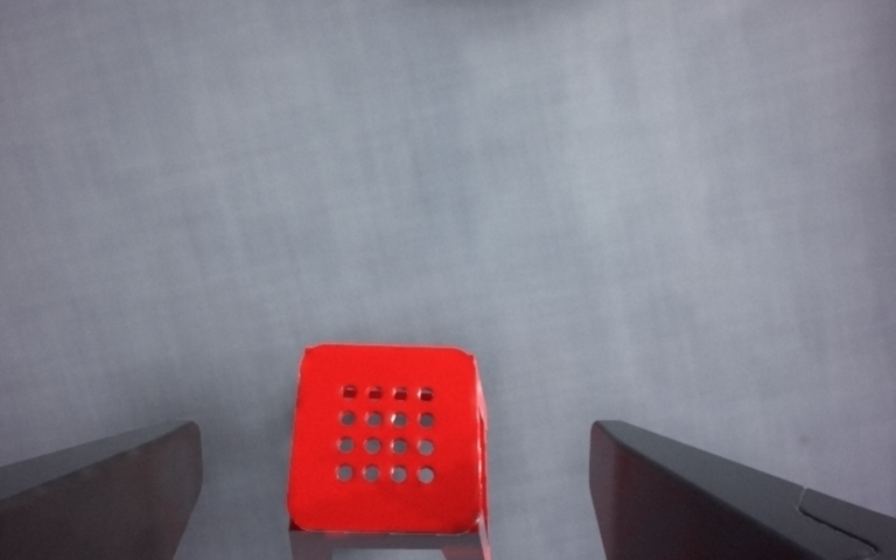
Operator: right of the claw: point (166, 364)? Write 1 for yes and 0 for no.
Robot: 0
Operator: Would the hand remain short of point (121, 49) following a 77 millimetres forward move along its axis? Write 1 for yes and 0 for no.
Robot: 0
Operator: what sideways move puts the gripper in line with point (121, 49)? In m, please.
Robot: Should be 0.053 metres to the left.
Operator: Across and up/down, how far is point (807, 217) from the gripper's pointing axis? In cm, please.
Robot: It's 7.6 centimetres to the right and 3.2 centimetres up.
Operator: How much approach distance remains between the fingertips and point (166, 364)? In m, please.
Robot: About 0.036 metres.
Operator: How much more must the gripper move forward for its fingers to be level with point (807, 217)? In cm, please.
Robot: I'd say 3.7 centimetres.
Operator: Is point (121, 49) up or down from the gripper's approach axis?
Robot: To aim directly at point (121, 49), the end effector must shift, in its own frame, up.
